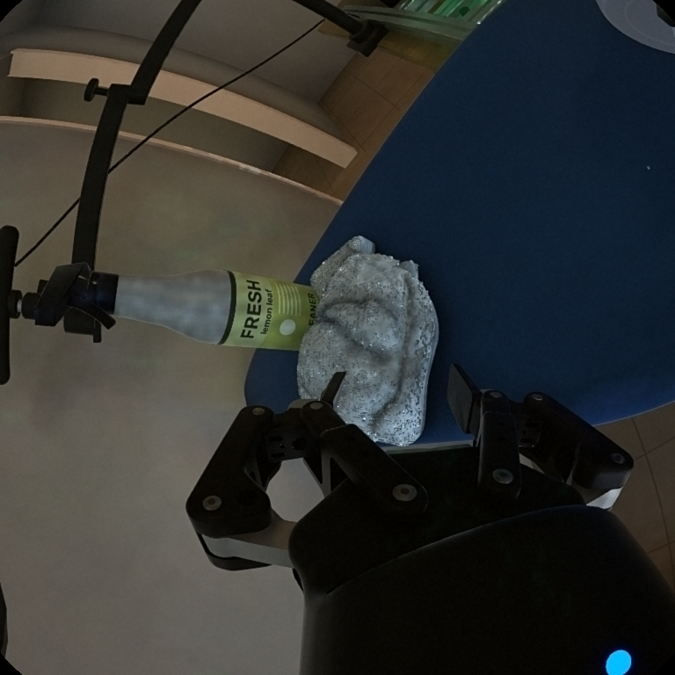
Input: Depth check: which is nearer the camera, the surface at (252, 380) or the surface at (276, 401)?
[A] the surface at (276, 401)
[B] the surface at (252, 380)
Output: A
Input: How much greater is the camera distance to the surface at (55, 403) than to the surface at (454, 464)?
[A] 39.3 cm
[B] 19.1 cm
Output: B
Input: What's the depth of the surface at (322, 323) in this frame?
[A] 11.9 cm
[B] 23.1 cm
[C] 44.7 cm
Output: B
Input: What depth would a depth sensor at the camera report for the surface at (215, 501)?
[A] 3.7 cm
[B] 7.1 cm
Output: B
